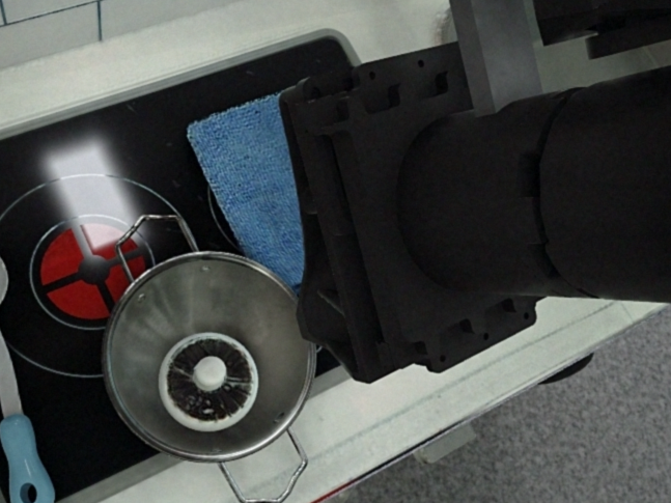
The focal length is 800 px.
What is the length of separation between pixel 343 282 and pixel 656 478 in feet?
3.426

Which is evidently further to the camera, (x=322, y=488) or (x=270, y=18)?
(x=270, y=18)

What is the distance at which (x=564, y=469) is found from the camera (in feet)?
3.660

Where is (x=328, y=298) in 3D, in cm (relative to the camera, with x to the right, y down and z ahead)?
(-0.3, 1.7, 29.2)

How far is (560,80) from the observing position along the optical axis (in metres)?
0.607

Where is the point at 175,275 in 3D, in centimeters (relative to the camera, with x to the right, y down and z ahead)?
(-7.7, 1.2, 38.2)

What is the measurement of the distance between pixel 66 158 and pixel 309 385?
0.577ft

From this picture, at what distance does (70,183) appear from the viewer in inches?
16.16

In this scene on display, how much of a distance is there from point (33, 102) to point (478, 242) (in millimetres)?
301

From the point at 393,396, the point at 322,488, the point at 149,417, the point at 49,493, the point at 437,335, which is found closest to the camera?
the point at 437,335

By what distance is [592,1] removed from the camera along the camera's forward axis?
0.165m

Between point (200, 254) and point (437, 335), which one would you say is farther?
point (200, 254)

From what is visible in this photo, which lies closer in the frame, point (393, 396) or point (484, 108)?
point (484, 108)

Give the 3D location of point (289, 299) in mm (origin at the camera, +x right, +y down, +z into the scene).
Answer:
(-22, 23, 384)

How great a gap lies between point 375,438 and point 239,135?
177 mm

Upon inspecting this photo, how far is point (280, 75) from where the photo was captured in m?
0.466

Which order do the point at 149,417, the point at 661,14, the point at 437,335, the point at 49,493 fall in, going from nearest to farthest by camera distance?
the point at 661,14 < the point at 437,335 < the point at 49,493 < the point at 149,417

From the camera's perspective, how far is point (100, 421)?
0.372 m

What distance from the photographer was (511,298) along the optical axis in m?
0.268

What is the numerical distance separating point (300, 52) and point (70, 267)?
7.36 inches

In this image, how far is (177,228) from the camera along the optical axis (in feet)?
1.365

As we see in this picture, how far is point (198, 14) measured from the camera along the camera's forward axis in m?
0.472

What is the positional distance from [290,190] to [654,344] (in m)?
0.958
